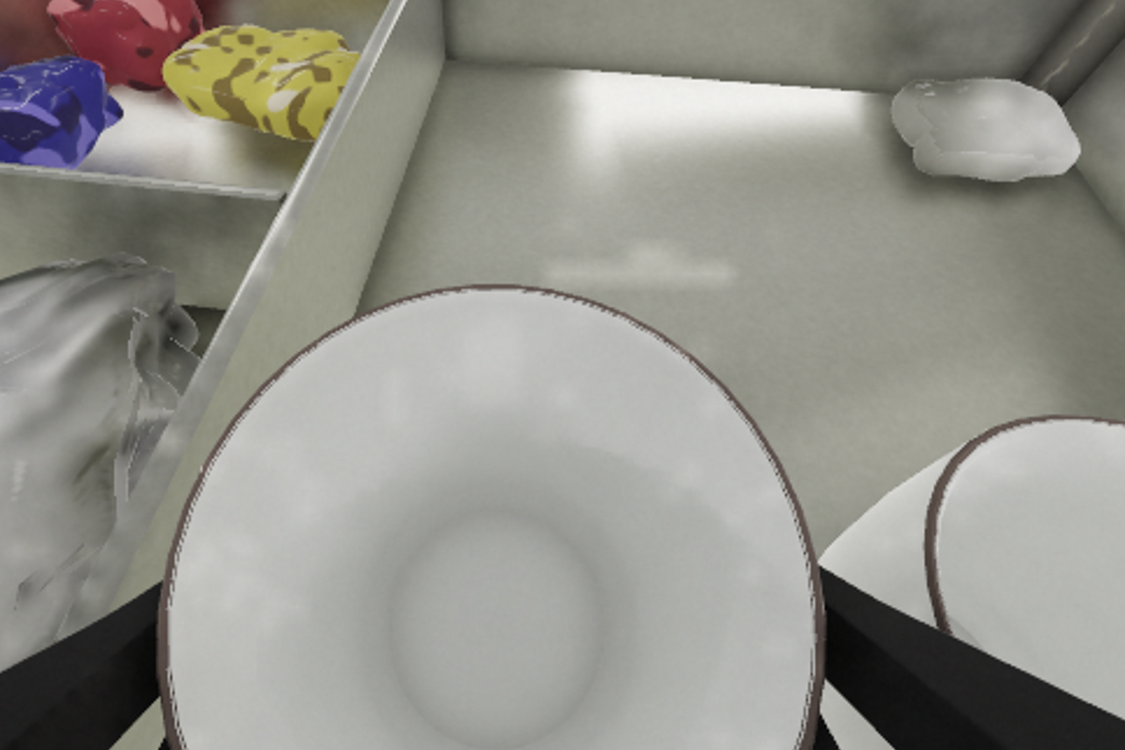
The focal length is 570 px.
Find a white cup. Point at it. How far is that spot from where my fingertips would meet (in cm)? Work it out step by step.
Where the fingertips would meet: at (493, 541), depth ~ 10.5 cm
White cup: at (480, 634), depth ~ 13.1 cm
Ahead = object depth - fingertip depth = 13.1 - 10.5 = 2.6 cm
Right of the fingertips ~ -0.3 cm
Down from the fingertips ~ 3.1 cm
Straight-line distance = sqrt(ahead**2 + right**2 + down**2) = sqrt(2.6**2 + (-0.3)**2 + 3.1**2) = 4.1 cm
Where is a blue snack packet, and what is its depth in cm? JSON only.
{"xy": [22, 112], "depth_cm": 23.7}
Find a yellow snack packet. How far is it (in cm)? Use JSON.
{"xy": [271, 89], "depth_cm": 26.3}
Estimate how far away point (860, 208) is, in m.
0.257
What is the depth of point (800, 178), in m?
0.269
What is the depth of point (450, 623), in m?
0.132
